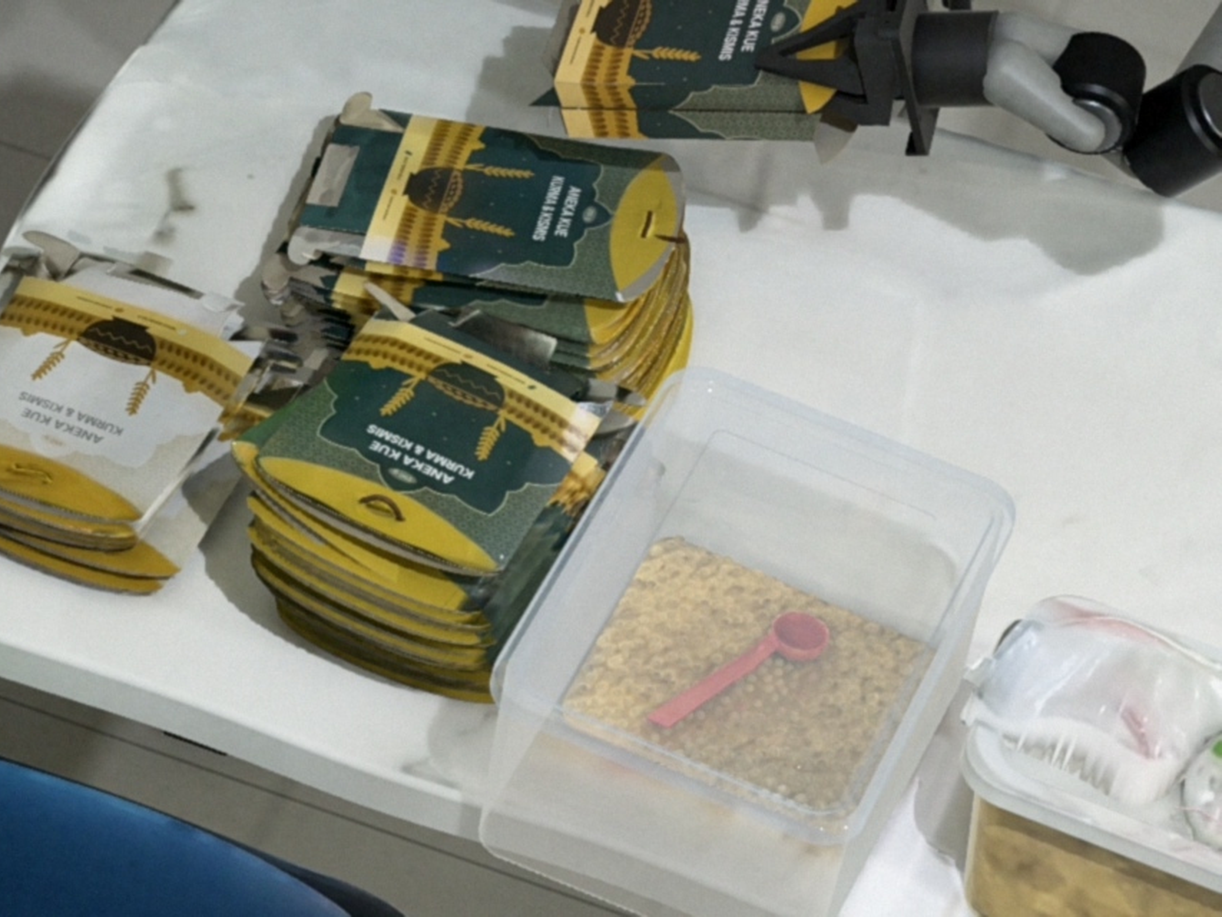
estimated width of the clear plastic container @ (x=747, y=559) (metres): 0.22
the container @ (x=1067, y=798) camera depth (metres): 2.72
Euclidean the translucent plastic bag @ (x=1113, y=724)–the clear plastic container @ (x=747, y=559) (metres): 0.23
